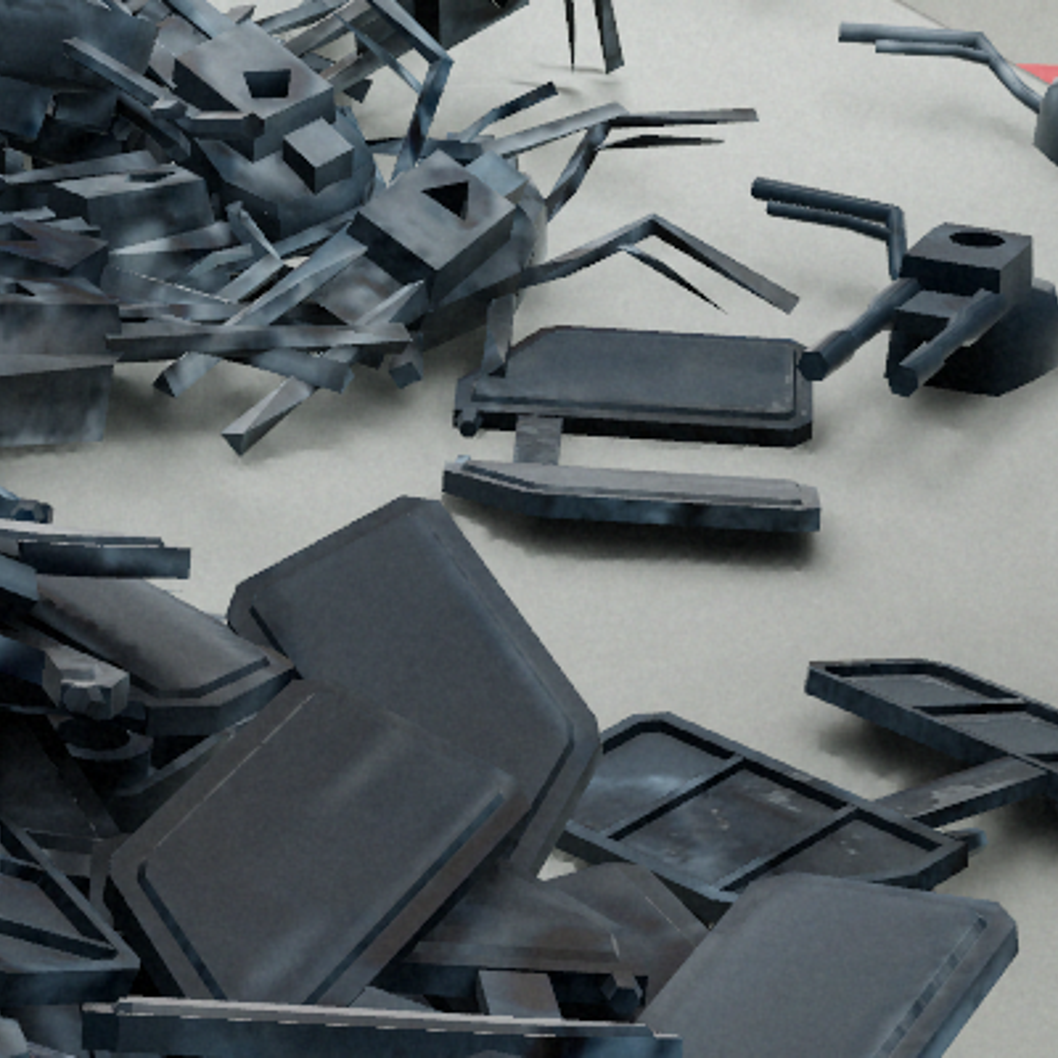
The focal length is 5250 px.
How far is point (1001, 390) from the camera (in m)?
0.658
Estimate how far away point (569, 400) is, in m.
0.636
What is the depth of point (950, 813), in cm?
51.3
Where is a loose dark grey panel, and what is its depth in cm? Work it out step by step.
Location: (554, 387)
Opposite edges: (452, 414), (811, 436)
Apparent size = √((811 - 452)² + (436 - 414)²) = 360 px
True size ≈ 4.4 cm
Depth = focal length · true size / apparent size = 5250 · 4.4 / 360 = 64.2 cm
